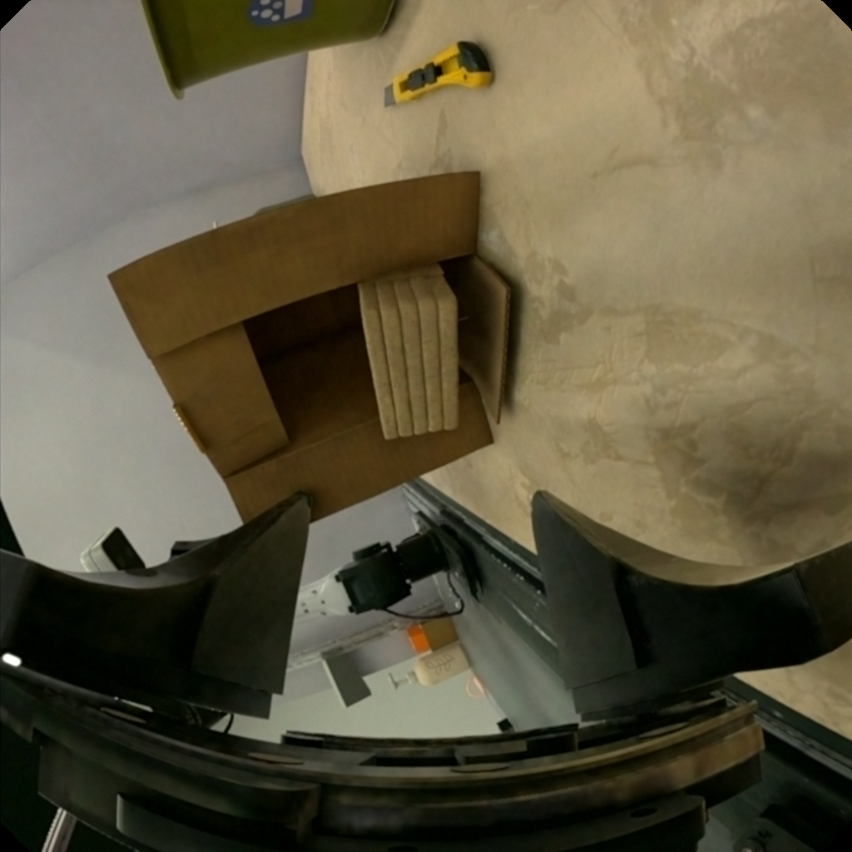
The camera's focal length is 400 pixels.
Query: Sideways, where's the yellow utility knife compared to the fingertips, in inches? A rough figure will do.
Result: right by 1
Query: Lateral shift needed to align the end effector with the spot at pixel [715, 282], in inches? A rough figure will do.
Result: right by 4
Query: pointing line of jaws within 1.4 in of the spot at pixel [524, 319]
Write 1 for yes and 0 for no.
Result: 0
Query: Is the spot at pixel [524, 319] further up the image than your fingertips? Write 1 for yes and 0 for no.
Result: 1
